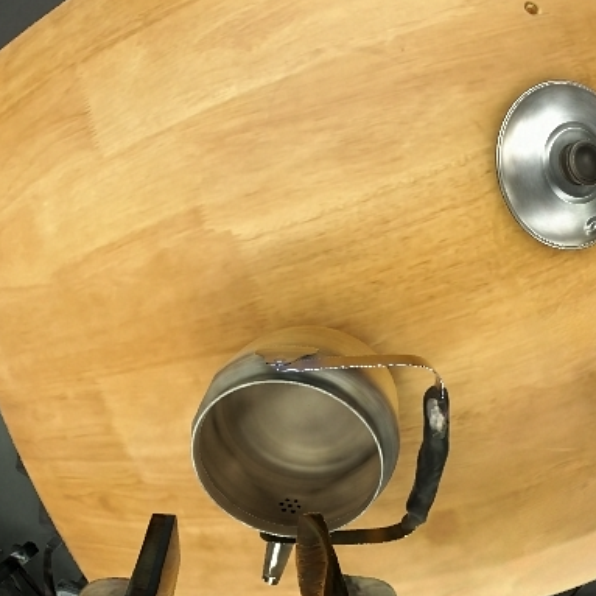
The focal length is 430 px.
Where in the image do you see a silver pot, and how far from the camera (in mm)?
[263, 425], 281 mm

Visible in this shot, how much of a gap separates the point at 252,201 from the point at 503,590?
371 millimetres

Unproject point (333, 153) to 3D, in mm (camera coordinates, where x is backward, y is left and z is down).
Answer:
(-235, -22, -82)

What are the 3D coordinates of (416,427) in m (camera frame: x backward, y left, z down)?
(-0.263, -0.077, 0.083)

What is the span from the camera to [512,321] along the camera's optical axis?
9.34 inches

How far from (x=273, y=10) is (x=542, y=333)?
10.09 inches

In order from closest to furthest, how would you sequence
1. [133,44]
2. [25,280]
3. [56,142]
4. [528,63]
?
[528,63], [133,44], [56,142], [25,280]

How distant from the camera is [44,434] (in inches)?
13.09

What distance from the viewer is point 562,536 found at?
10.29 inches

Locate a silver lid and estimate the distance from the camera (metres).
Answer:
(570,151), 0.182 metres

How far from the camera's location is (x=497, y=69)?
20.6cm

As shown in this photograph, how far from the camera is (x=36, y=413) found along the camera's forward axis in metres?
0.328

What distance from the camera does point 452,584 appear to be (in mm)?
287

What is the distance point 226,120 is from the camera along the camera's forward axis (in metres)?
0.242

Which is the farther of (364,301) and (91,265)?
(91,265)

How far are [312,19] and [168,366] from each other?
245 millimetres

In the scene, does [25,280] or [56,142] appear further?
[25,280]

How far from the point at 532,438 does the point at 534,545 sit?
0.349 feet

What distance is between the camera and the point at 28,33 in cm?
25.1
